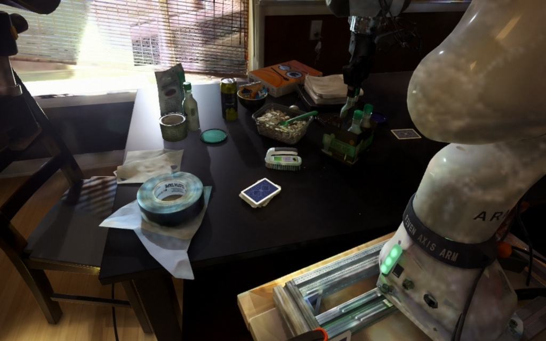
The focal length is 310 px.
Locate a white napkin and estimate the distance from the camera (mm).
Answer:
[167,252], 650 mm

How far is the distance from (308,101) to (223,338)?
85.9 centimetres

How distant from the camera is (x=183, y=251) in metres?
0.658

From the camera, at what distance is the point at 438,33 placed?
84.80 inches

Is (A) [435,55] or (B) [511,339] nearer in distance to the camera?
(A) [435,55]

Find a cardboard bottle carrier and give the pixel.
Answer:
(337, 145)

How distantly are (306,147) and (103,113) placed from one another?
1.472 meters

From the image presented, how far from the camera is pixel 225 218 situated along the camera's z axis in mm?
753

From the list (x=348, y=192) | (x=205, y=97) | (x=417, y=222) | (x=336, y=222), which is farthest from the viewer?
(x=205, y=97)

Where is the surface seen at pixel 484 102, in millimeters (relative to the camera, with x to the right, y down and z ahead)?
(187, -60, 273)

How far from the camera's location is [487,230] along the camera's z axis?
1.310 feet

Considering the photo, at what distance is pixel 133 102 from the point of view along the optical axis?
1900 mm

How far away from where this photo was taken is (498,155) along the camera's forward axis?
1.237 ft

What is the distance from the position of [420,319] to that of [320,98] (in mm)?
869

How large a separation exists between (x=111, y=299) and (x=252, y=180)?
761 millimetres

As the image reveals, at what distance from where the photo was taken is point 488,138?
0.998 feet

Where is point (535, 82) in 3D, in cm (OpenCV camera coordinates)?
(23.0, -7.7, 27.1)

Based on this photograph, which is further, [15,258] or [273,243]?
[15,258]

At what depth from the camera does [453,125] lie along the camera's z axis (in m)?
0.293
